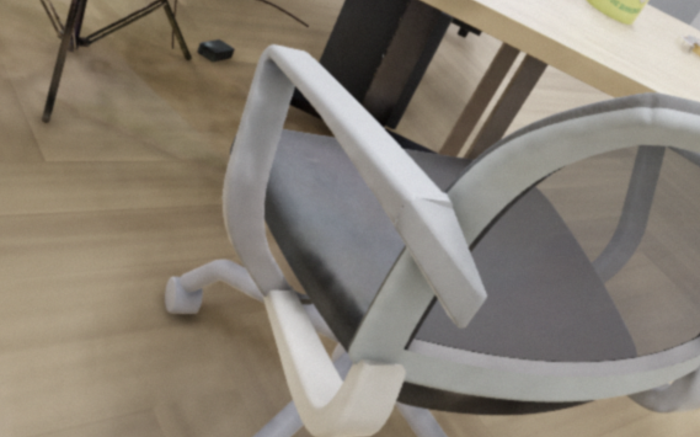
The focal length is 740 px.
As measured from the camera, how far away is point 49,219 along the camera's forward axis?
1281 mm

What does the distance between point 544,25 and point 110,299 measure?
784 mm

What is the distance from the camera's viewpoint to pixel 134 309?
1.207 m

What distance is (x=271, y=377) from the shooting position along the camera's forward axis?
3.993 ft

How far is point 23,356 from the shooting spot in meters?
1.059

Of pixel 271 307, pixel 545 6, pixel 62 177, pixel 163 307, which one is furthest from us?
pixel 62 177

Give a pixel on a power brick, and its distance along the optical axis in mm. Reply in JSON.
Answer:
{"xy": [213, 51], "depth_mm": 1934}

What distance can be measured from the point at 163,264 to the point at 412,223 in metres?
0.899

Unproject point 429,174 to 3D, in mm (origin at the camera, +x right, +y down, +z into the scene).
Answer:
(107, -60, 996)

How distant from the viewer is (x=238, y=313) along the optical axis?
4.253ft

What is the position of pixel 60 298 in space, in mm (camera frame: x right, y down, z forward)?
(-452, 125, 1164)

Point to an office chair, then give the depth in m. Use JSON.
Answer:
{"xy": [556, 229], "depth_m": 0.576}

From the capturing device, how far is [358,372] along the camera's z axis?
23.79 inches

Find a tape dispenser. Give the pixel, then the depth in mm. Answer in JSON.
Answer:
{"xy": [683, 44], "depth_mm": 1147}

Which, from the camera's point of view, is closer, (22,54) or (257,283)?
(257,283)

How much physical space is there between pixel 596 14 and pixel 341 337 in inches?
26.65

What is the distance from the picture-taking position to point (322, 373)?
0.699 metres

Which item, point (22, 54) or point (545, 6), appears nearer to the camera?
point (545, 6)

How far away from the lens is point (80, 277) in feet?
3.976

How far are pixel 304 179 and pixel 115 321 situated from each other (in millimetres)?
501
